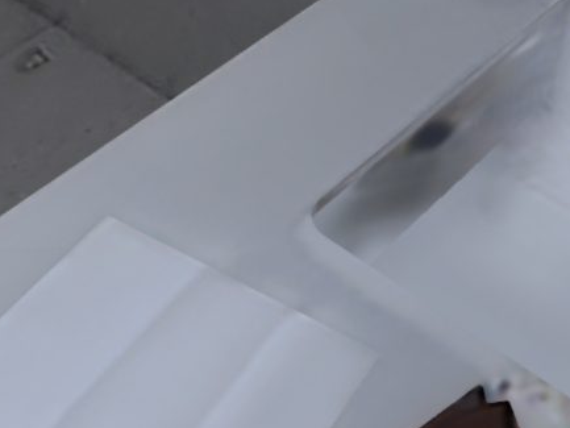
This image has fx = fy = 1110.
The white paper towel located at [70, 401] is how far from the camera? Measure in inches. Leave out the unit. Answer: 26.3
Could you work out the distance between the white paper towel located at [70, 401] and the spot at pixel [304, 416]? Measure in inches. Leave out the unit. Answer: 5.6
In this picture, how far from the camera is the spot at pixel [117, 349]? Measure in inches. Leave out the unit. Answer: 27.5
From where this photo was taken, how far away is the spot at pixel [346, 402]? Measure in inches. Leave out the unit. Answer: 27.3
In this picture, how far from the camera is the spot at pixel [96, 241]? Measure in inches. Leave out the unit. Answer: 29.9
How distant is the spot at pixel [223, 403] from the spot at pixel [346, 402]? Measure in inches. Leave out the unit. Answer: 3.0
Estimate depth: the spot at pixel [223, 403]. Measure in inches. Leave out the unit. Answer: 26.8
